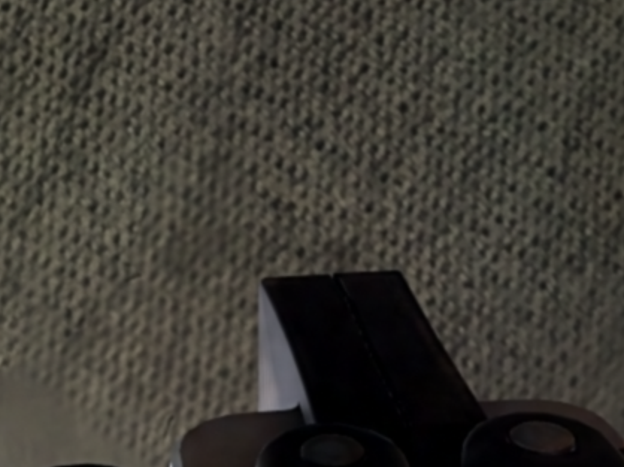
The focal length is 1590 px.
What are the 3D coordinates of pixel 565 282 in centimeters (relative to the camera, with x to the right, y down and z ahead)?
(5.2, 1.0, 33.7)

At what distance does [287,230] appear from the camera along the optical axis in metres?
0.327

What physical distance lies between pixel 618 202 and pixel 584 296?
0.071 feet

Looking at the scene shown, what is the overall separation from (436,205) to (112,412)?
0.079m

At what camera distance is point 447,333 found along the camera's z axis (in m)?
0.330

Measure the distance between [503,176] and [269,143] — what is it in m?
0.049

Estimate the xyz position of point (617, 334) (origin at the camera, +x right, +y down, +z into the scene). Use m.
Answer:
(0.063, 0.021, 0.342)

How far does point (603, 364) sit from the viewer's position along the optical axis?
1.119 feet

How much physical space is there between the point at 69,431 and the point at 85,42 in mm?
82

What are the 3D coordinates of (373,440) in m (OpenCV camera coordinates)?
(0.005, 0.016, 0.125)

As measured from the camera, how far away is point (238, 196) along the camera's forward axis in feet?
1.069

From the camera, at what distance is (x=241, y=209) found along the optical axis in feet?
1.069

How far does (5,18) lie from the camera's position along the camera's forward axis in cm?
32.9

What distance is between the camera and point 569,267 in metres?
0.338

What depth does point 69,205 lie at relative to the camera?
1.067 feet

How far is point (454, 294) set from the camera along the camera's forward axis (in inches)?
13.03
